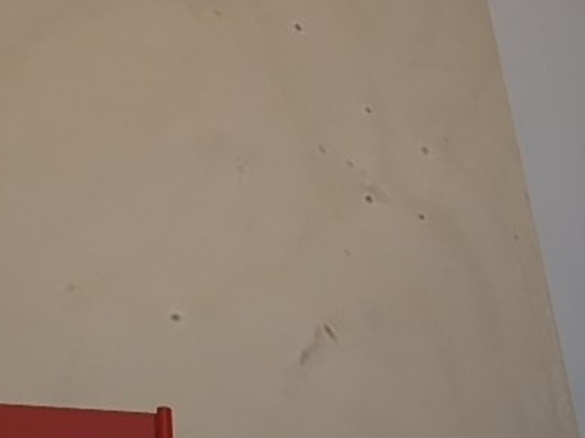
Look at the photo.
depth at the spot at (430, 302) (cm) ... 32.9
depth at the spot at (370, 416) (cm) ... 30.5
depth at the spot at (9, 354) (cm) ... 29.4
depth at the spot at (453, 319) (cm) ... 32.7
depth at the spot at (304, 124) (cm) ... 35.6
depth at the spot at (61, 334) (cm) ... 30.1
the spot at (507, 179) depth value (cm) ... 35.9
